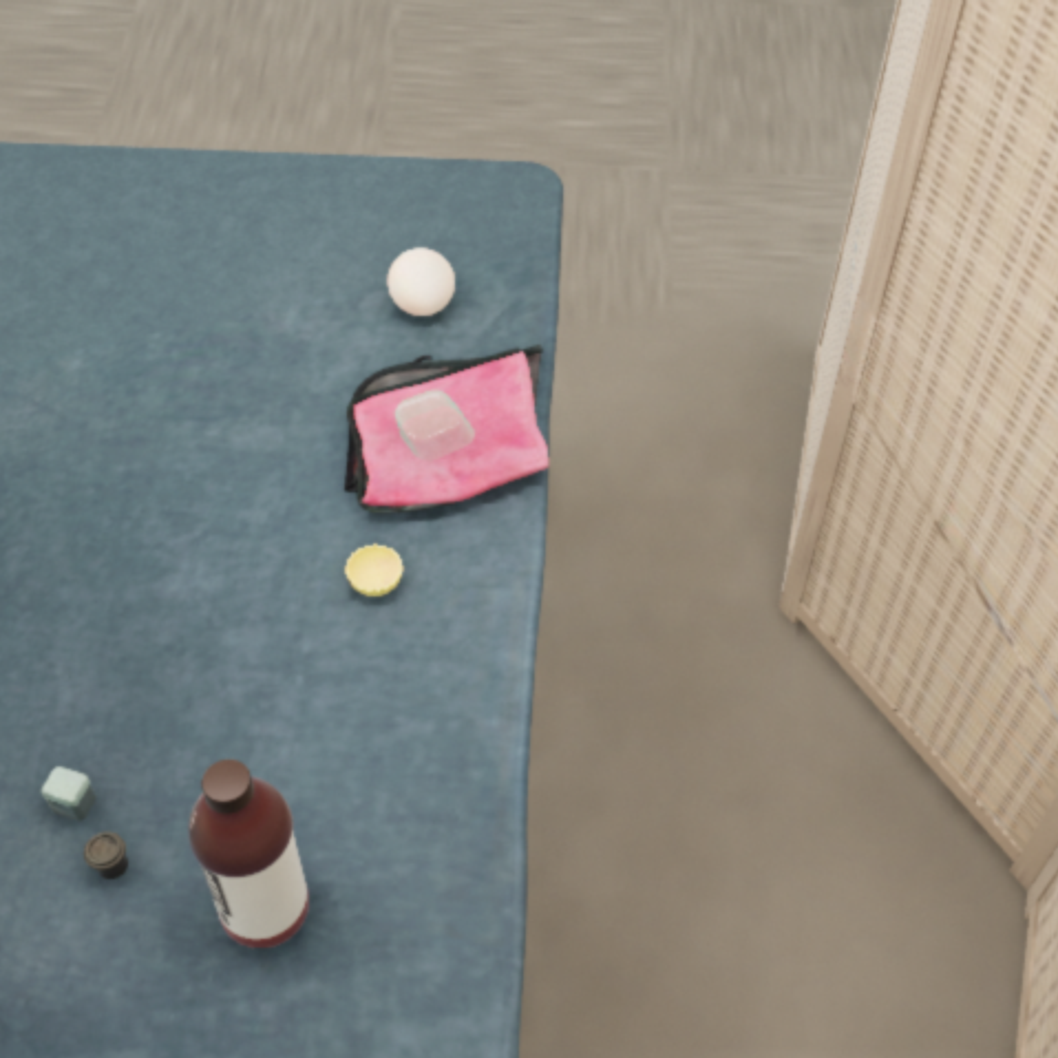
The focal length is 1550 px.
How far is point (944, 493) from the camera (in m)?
1.72
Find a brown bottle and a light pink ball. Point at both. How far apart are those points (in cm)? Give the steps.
Brown bottle: pixel (255, 913), depth ≈ 105.6 cm
Light pink ball: pixel (420, 277), depth ≈ 143.6 cm
Offset across the image ≈ 49.8 cm
Depth offset = 143.6 - 105.6 = 38.0 cm
Total distance = √(offset across the image² + depth offset²) = √(49.8² + 38.0²) = 62.6 cm
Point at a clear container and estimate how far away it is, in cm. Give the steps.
Location: (429, 431)
Edge pixels: (418, 395), (447, 454)
Span in the image = √((447 - 418)² + (454 - 395)²) = 66 px
Actual span ≈ 5.8 cm
Depth = focal length × actual span / span in the image = 1550 × 5.8 / 66 = 136.2 cm
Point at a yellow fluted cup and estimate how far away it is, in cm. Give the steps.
Location: (369, 573)
Edge pixels: (347, 570), (401, 570)
Span in the image = 401 - 347 = 54 px
Actual span ≈ 4.5 cm
Depth = focal length × actual span / span in the image = 1550 × 4.5 / 54 = 129.2 cm
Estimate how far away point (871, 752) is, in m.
2.07
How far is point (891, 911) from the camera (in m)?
1.94
